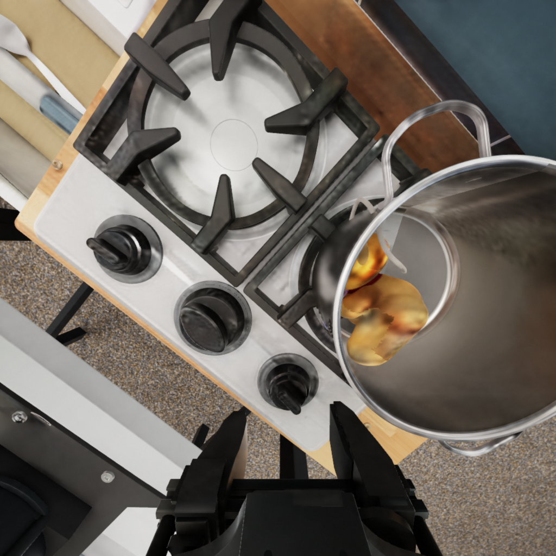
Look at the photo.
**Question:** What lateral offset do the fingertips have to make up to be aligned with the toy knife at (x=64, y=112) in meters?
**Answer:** 0.242 meters left

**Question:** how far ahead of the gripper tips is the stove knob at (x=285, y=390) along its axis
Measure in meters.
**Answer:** 0.020 meters

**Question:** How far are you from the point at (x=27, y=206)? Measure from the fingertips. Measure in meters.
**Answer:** 0.244 meters

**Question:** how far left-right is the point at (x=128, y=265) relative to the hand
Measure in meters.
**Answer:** 0.106 meters left

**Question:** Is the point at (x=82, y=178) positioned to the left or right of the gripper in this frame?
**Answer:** left

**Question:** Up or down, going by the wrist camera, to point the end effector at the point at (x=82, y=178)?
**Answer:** up

